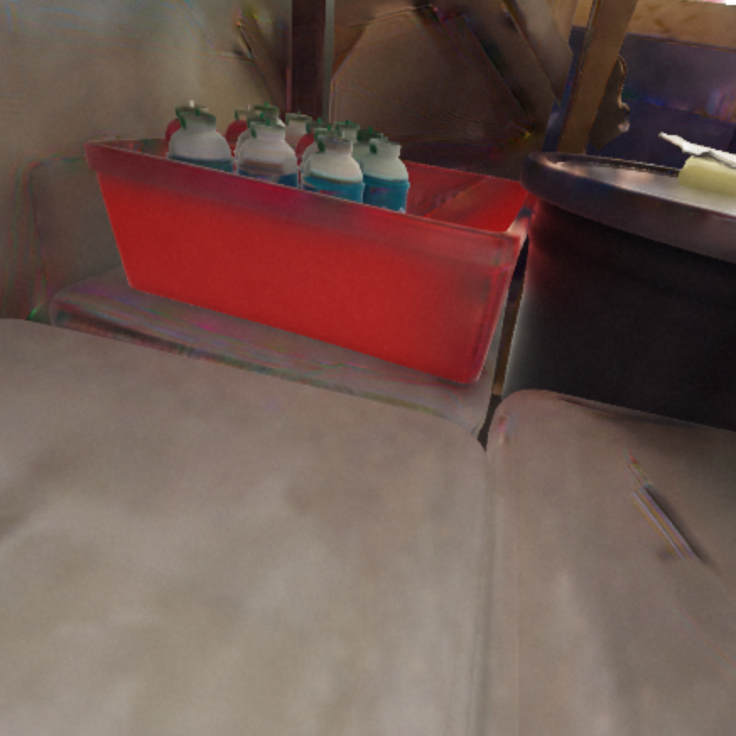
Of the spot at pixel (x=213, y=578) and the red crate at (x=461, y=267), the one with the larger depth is the red crate at (x=461, y=267).
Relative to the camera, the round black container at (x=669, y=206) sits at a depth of 338 millimetres.
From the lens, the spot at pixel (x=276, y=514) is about 312 millimetres away.
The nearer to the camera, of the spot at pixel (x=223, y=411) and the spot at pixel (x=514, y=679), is the spot at pixel (x=514, y=679).
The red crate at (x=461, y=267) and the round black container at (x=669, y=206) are 193 millimetres apart.
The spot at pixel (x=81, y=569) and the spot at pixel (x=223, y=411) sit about 137 millimetres from each other.
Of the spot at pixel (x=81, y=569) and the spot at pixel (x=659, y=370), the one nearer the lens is the spot at pixel (x=81, y=569).
